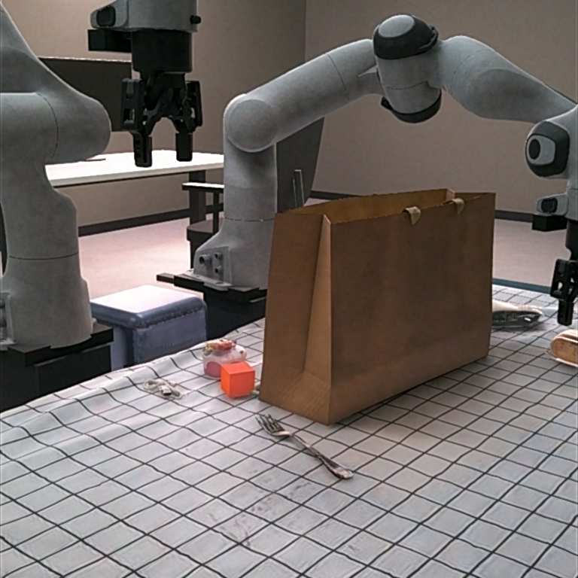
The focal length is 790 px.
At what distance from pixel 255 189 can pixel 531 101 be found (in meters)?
0.54

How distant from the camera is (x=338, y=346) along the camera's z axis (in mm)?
987

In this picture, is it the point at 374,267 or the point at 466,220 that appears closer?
the point at 374,267

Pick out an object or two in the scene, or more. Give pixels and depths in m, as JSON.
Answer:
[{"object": "brown paper bag", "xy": [356, 310], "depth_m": 1.001}, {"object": "white coiled cord", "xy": [165, 388], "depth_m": 1.101}, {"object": "orange cube block", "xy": [235, 381], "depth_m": 1.096}]

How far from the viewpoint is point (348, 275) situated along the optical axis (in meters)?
0.97

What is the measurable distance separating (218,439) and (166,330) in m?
0.52

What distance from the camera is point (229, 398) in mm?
1097

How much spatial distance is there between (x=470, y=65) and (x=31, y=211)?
0.79 meters

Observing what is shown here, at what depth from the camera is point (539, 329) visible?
4.717 ft

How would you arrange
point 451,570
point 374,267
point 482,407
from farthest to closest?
point 482,407 > point 374,267 > point 451,570

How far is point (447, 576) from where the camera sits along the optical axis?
0.70m

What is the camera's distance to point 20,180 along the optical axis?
3.836ft

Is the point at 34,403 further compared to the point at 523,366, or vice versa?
the point at 523,366

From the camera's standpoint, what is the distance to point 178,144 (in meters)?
1.04

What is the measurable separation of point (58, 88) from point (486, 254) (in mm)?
715

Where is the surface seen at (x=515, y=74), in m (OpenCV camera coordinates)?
(0.394, -0.371, 1.374)

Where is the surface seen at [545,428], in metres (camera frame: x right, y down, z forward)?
(0.330, 0.180, 1.019)

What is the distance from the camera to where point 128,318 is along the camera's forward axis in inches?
55.84
